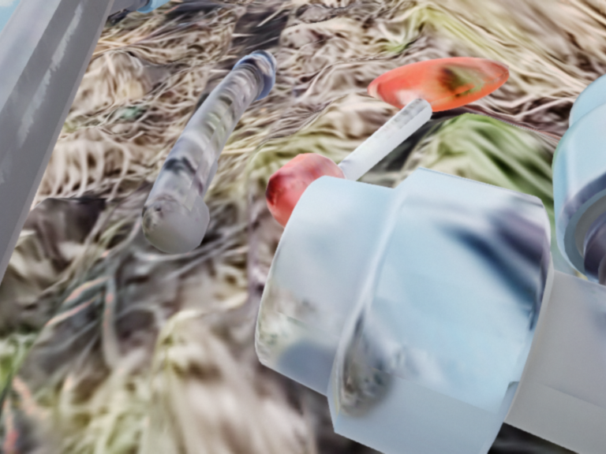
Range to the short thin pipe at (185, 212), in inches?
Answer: 7.4 in
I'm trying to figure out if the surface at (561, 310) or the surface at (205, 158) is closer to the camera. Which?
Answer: The surface at (561, 310)
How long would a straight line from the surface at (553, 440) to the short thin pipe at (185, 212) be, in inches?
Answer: 5.0 in
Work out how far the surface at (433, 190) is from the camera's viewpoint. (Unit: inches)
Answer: 4.6 in
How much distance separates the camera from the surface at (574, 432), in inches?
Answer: 4.5 in
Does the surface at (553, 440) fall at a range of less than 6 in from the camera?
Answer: Yes
